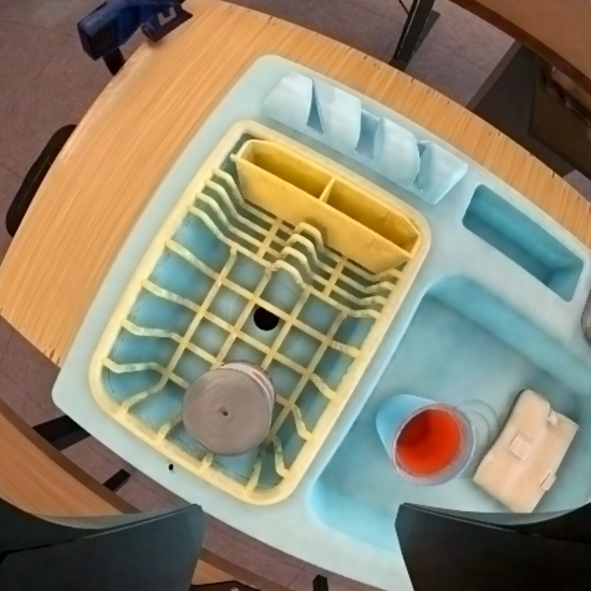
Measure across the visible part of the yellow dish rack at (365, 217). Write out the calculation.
True size ~ 13.2 cm
Edge pixels: (146, 250), (363, 373)
Size in pixels = sqrt((363 - 146)**2 + (373 - 250)**2) = 249 px
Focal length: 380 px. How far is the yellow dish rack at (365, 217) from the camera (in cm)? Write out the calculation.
Distance from the camera = focal length * true size / size in pixels = 380 * 13.2 / 249 = 20.1 cm
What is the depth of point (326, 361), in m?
0.248
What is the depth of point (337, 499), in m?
0.228
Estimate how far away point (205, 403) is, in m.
0.179
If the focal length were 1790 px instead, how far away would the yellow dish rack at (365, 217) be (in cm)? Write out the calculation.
Distance from the camera = focal length * true size / size in pixels = 1790 * 13.2 / 249 = 94.9 cm
